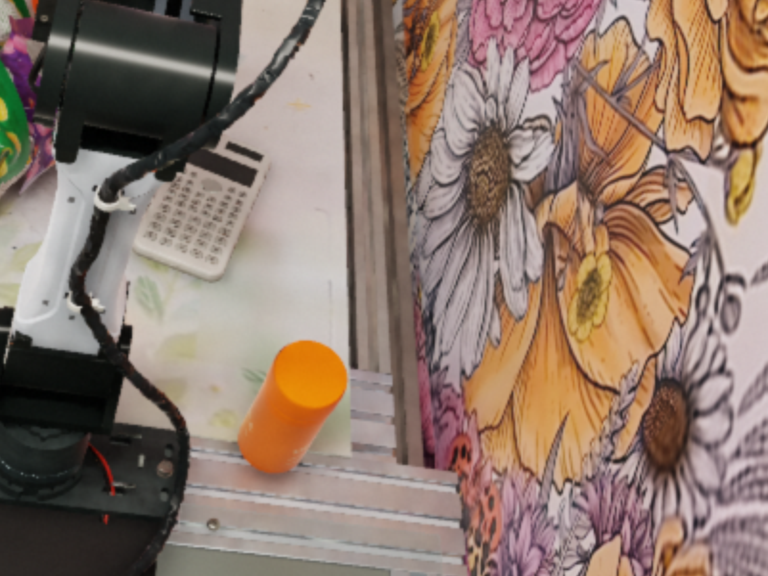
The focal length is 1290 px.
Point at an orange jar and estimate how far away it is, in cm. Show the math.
Position in the image: (282, 446)
Opposite edges: (245, 415), (306, 450)
Apparent size = √((306 - 245)² + (450 - 415)²) = 70 px
Physical size ≈ 5.1 cm
Depth = focal length × physical size / apparent size = 1290 × 5.1 / 70 = 94.0 cm
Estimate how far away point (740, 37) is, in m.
0.740
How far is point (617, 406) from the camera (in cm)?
78.8
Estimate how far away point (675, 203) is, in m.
0.772
